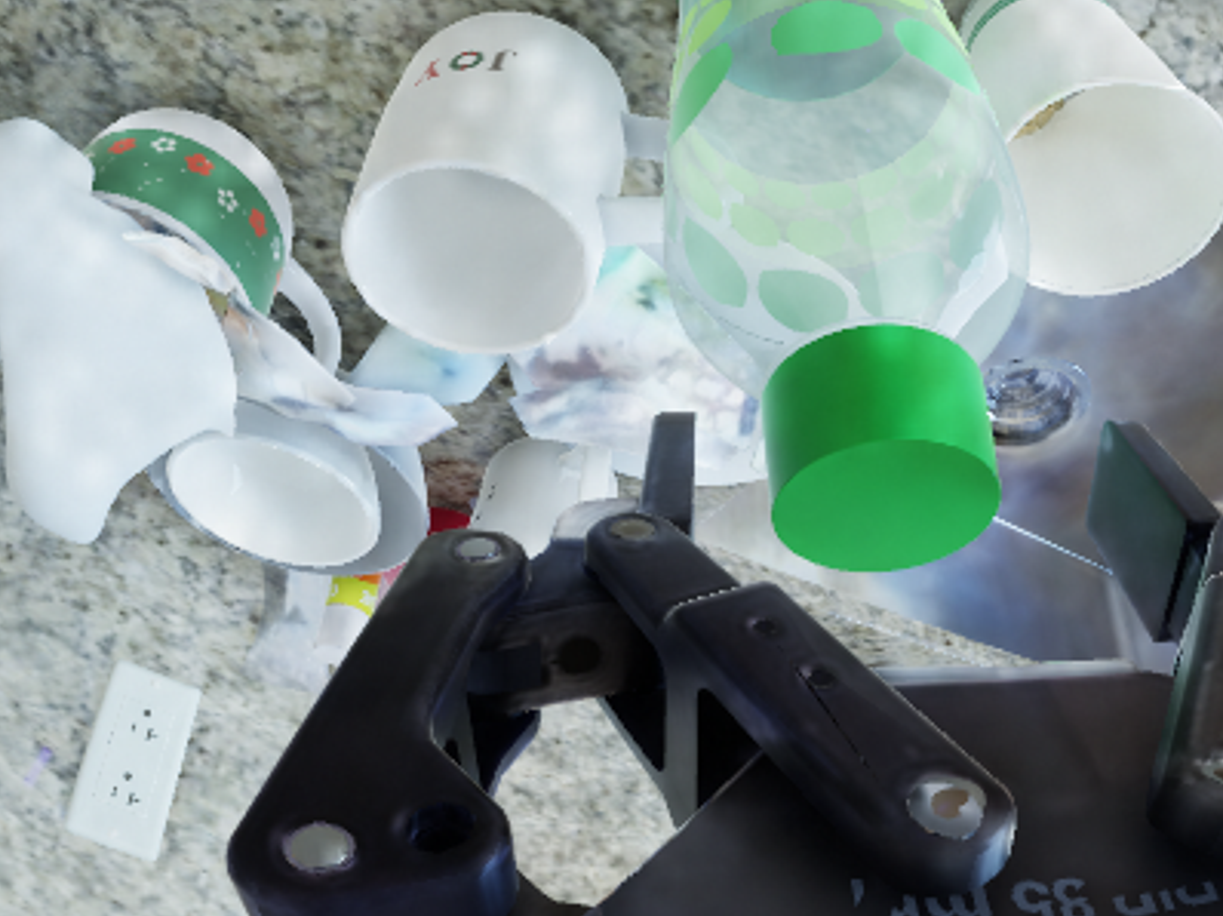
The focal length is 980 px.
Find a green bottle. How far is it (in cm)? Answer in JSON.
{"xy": [825, 225], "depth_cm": 17.9}
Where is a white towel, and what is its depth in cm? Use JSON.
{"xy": [93, 336], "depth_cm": 30.9}
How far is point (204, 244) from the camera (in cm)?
34.5
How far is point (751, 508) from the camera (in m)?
0.72
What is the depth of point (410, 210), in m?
0.38
